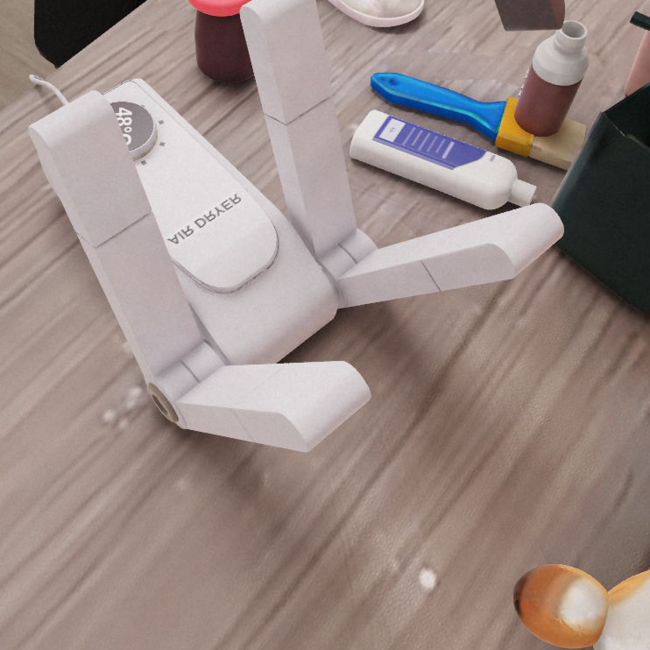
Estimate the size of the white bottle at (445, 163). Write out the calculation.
True span ≈ 12.4 cm
Endpoints: (356, 129), (511, 189)
Span in the image = √((511 - 356)² + (189 - 129)²) = 166 px
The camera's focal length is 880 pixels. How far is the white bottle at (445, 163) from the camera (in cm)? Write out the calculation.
Depth = focal length × true span / span in the image = 880 × 12.4 / 166 = 65.7 cm
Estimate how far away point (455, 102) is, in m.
0.699
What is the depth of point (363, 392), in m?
0.373
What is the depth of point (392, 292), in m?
0.521
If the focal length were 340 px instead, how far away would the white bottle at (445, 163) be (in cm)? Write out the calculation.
Depth = focal length × true span / span in the image = 340 × 12.4 / 166 = 25.4 cm
